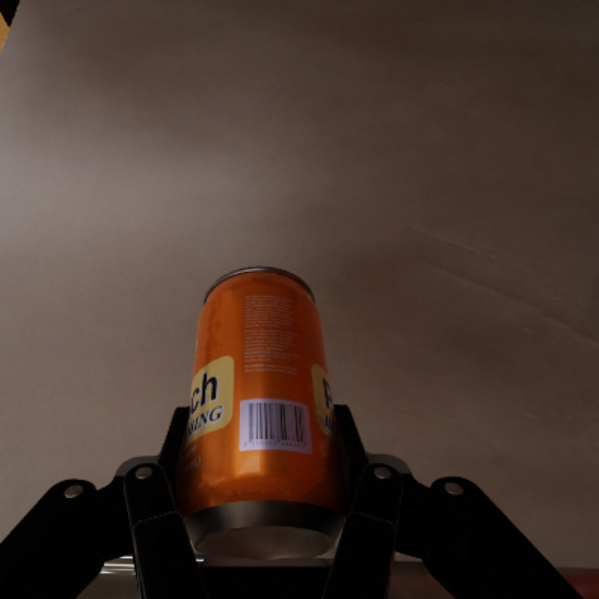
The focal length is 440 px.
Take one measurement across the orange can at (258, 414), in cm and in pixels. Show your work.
Real size ≈ 5.2 cm
Edges: (188, 414), (334, 414)
Apparent size = 334 − 188 = 146 px
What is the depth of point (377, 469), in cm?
12.9
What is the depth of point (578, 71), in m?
0.385
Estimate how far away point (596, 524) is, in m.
0.249
